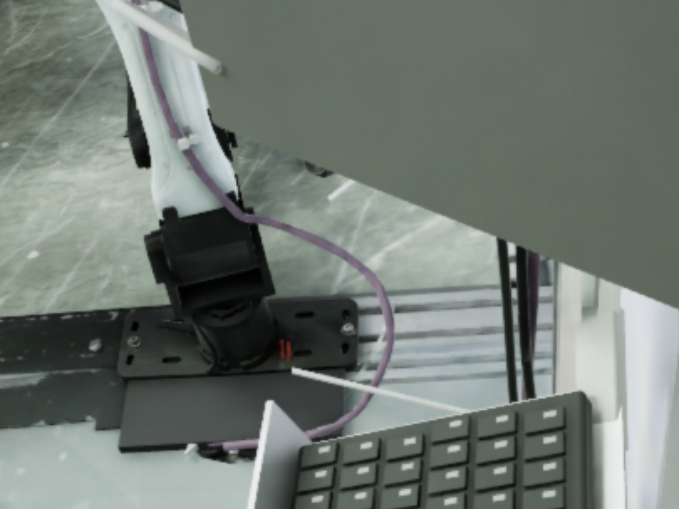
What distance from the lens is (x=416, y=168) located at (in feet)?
1.580

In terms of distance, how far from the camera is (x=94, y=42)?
4.652 feet

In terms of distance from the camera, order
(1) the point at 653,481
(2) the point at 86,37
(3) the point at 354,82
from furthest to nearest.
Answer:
1. (2) the point at 86,37
2. (1) the point at 653,481
3. (3) the point at 354,82

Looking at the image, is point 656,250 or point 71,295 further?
point 71,295

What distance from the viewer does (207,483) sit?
1031mm

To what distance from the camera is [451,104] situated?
1.456ft

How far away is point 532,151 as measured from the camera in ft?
1.430

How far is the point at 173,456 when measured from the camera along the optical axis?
3.448ft

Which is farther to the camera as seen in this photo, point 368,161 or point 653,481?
point 653,481

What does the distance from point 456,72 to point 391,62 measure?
1.07 inches

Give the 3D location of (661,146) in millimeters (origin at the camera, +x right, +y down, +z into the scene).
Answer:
(99, -33, 398)

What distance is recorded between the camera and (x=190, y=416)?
3.488 feet

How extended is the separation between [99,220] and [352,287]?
0.856 ft

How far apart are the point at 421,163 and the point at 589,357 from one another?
20.7 cm

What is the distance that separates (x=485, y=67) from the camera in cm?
42.1

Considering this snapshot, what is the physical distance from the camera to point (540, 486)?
60.4 cm

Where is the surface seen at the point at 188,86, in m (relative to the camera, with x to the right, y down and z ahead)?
(-0.109, -0.122, 0.957)

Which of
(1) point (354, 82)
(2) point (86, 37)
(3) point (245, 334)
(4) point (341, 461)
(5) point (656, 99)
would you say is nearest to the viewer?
(5) point (656, 99)

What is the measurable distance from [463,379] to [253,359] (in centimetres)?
17.3

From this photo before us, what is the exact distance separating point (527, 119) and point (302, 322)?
0.694m

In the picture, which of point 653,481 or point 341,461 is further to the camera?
point 653,481

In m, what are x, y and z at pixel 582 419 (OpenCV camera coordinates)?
(0.116, 0.079, 0.618)

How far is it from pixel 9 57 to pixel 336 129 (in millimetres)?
1001
